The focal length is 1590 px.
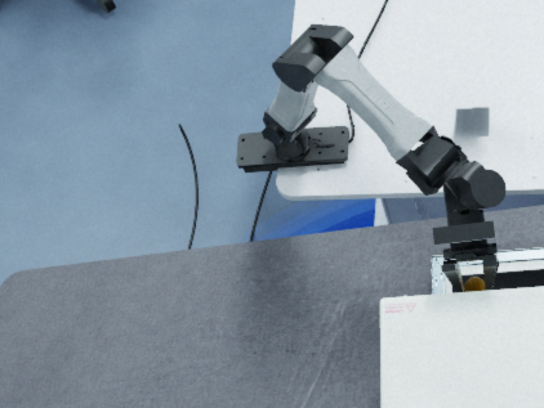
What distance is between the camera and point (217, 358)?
263.3 centimetres

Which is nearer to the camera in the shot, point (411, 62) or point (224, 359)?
point (224, 359)

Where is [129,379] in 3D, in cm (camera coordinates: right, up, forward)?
(-23.5, -29.0, 264.6)

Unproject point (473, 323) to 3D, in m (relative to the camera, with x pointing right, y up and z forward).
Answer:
(0.299, -0.178, 2.346)

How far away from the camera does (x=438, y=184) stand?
2.400 m

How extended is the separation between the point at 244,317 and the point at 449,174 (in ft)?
1.560

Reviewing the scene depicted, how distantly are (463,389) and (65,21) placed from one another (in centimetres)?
212.5

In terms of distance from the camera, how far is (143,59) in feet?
13.104

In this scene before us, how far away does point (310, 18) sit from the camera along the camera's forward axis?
9.750 ft

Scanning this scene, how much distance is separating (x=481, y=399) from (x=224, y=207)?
1513mm

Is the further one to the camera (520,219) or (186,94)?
(186,94)

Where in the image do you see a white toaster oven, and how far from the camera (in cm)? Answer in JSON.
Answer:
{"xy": [524, 341], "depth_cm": 231.4}

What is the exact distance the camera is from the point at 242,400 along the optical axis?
2.582 meters

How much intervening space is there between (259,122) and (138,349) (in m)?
1.243

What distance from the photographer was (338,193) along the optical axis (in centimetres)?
276.0

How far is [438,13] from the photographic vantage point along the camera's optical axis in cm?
291.7

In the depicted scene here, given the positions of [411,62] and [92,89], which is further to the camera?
[92,89]

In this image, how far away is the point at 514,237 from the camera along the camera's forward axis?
2641 mm
